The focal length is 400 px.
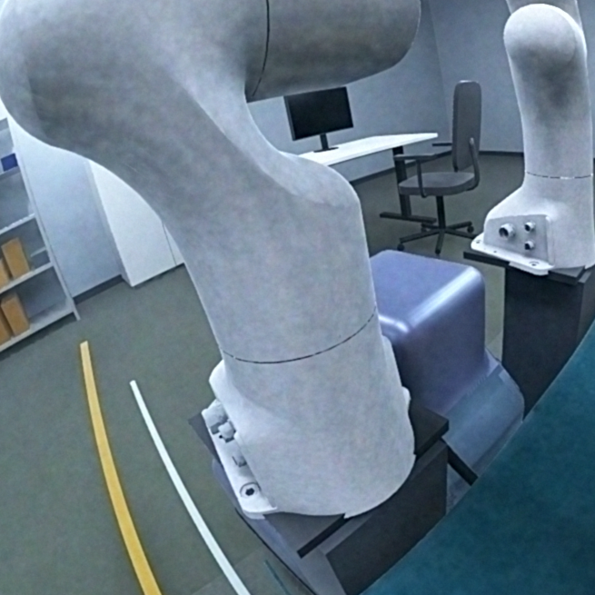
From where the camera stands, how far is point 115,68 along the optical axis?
13.0cm

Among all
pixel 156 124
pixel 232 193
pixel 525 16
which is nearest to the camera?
pixel 156 124

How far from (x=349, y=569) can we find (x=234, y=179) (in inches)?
11.82

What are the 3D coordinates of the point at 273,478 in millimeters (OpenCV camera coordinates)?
(-19, 127, 258)

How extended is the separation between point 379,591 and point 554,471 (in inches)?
6.45

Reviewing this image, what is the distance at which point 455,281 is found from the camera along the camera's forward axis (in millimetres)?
498

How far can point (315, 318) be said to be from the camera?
0.681 feet

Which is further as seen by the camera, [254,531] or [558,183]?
[254,531]

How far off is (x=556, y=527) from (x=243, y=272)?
0.27m

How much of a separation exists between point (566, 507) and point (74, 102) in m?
0.38

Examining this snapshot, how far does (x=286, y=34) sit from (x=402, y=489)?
315 millimetres

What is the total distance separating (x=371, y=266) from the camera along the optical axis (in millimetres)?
597

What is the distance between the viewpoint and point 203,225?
0.604 feet

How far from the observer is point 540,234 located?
0.50 m

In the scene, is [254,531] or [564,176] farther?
[254,531]

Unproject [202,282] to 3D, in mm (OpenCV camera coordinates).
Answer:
(-52, -8, 212)

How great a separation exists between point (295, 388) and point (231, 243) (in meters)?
0.09

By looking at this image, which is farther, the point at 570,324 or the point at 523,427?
the point at 570,324

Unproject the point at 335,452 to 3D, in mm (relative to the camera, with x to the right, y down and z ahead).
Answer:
(24, 102, 245)

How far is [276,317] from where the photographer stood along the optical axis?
20.4 centimetres

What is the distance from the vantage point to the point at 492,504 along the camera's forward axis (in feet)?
0.78

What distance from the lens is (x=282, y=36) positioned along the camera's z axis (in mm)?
160

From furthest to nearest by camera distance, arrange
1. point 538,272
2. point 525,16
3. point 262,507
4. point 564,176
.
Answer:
point 538,272 > point 564,176 > point 525,16 > point 262,507
